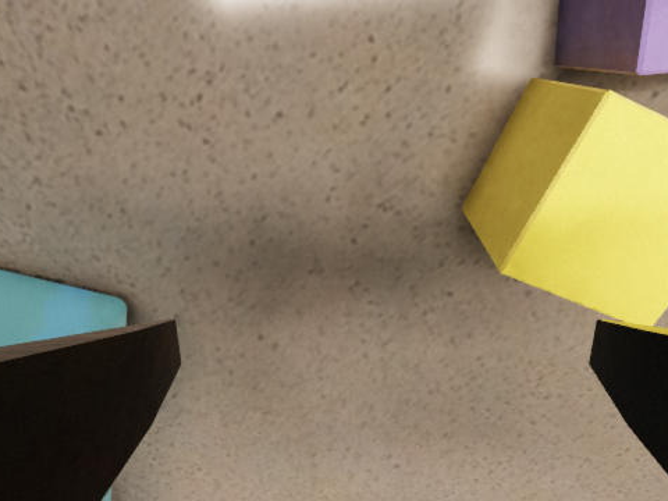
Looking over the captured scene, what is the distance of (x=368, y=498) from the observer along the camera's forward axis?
26.3 centimetres

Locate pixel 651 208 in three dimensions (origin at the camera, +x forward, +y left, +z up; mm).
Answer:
(123, -89, 12)

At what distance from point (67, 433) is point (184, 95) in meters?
0.144

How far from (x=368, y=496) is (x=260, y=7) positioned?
0.828 feet

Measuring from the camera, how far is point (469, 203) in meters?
0.180

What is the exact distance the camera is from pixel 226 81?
0.175 metres

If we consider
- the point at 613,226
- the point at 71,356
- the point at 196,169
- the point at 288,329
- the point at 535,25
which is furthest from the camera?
the point at 288,329

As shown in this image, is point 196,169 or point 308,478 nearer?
point 196,169

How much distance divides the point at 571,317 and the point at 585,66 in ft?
0.382

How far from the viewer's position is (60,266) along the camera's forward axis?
0.694ft

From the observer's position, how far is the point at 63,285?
209 millimetres

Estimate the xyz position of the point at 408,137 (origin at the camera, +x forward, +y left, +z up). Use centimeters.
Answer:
(17.8, -3.0, 4.5)

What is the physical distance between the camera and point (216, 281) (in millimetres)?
210

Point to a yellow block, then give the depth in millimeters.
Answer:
(647, 178), 120 millimeters

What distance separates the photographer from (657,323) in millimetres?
205

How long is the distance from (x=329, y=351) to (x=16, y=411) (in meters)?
0.174

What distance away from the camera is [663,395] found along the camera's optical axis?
6.9 centimetres
